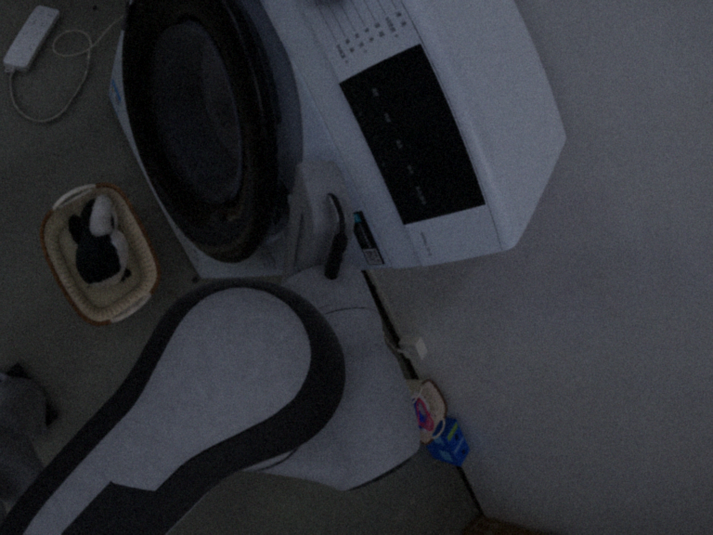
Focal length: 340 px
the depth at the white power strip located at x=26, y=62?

I'd estimate 49.4cm.

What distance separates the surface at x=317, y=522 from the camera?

111.6cm or so.

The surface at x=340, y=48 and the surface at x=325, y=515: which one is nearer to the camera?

It's the surface at x=340, y=48.

